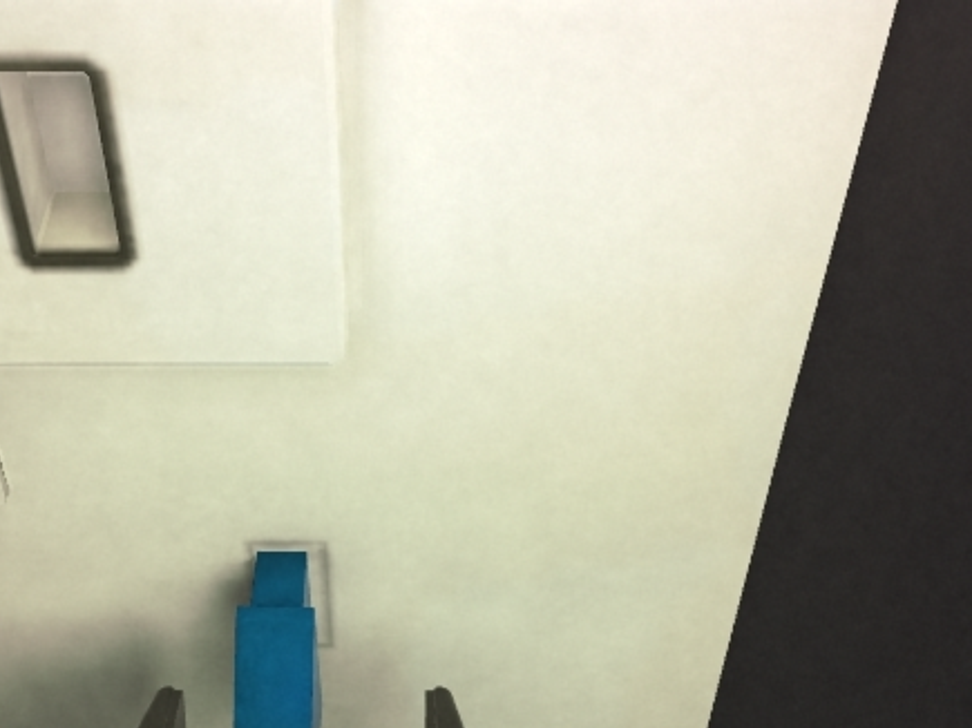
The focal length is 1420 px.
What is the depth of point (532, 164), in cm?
13.8
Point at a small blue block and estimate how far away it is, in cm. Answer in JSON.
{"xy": [280, 646], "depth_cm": 16.8}
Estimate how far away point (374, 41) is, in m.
0.13
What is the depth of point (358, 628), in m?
0.19
